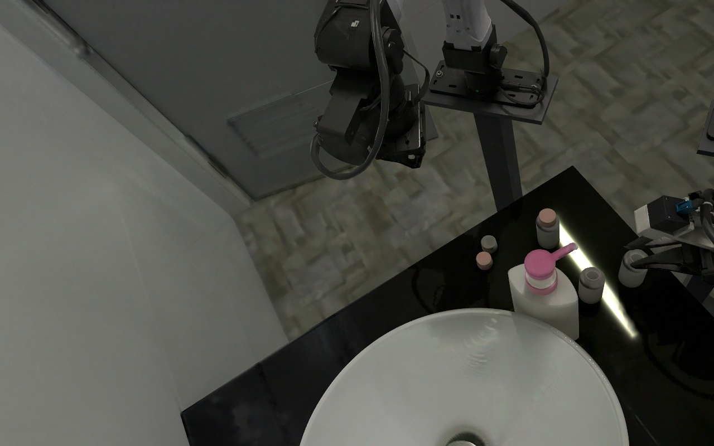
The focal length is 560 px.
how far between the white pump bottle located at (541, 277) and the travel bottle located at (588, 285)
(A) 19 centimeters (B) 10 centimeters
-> (A) 19 centimeters
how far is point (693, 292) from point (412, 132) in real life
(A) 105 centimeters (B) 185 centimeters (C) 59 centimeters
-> (A) 105 centimeters
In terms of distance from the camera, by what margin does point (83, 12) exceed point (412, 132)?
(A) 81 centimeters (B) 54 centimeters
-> (B) 54 centimeters
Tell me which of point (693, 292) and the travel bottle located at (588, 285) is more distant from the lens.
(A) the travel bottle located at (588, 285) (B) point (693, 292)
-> (B) point (693, 292)
